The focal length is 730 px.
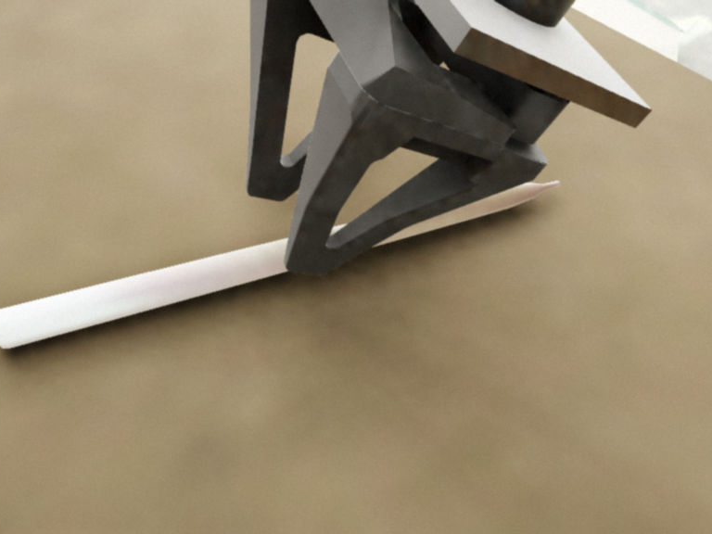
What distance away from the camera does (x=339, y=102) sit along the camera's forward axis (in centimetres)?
16.8

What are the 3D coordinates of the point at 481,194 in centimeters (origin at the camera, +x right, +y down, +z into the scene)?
(3.6, -2.1, 20.7)

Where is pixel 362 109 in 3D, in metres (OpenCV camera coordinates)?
(0.001, -0.035, 0.162)

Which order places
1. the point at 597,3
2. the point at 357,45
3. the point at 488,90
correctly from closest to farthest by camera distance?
the point at 357,45 → the point at 488,90 → the point at 597,3

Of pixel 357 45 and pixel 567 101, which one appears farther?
pixel 567 101

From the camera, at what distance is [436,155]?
19.4 centimetres

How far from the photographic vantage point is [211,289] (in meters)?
0.235

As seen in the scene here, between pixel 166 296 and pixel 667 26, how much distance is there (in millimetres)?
897

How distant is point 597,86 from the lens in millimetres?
162

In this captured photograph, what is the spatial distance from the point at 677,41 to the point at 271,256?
2.790ft

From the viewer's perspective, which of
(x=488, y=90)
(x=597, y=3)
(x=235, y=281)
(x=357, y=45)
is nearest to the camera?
(x=357, y=45)

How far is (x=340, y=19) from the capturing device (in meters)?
0.172

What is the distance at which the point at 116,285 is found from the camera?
0.742 ft

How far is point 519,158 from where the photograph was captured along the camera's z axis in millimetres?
191

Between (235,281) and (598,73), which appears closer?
(598,73)

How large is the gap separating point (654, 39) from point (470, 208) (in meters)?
0.781

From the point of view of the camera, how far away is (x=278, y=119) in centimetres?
22.5

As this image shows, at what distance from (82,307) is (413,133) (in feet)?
0.382

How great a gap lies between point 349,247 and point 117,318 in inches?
2.95

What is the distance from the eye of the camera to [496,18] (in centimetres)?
15.3

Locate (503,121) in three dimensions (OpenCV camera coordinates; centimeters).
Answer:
(3.7, -3.6, 18.2)

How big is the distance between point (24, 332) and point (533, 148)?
0.156m

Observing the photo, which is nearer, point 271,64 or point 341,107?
point 341,107
